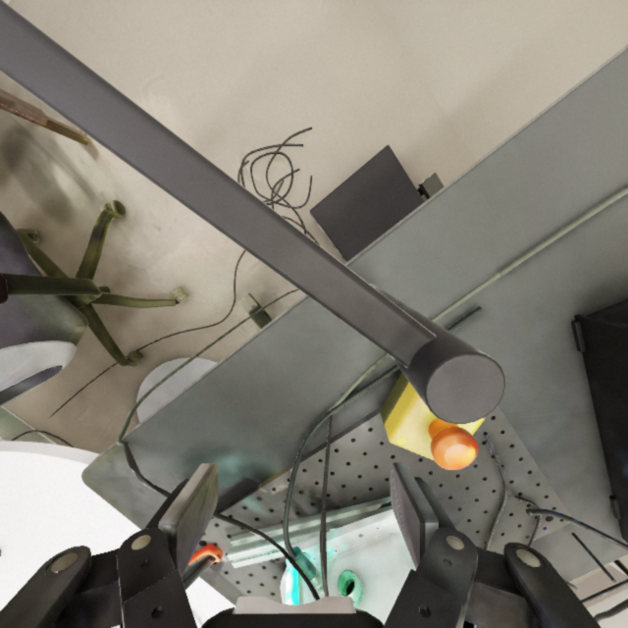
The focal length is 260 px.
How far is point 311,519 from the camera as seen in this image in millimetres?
345

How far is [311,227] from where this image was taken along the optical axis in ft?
3.504

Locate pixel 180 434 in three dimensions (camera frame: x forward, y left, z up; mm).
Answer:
(325, 169, -152)

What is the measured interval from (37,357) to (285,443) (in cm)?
66.0

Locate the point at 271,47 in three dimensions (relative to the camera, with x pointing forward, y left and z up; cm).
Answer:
(91.2, 15.2, 94.6)

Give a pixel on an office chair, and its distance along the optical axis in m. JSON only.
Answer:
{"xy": [26, 359], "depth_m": 0.572}

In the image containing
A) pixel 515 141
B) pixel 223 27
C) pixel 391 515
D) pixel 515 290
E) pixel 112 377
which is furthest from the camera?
pixel 112 377

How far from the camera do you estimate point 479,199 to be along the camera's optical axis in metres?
0.257

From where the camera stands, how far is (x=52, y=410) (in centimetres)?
128.0

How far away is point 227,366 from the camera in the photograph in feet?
0.989

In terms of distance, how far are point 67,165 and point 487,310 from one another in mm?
1477

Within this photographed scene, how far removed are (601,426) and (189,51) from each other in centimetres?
146.3

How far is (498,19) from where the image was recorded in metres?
0.897

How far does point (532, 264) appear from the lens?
0.898 ft

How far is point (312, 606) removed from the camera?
2.55 inches

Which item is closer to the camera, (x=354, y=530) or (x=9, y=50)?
(x=9, y=50)

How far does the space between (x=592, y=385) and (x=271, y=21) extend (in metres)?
1.338

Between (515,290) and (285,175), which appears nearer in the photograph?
(515,290)
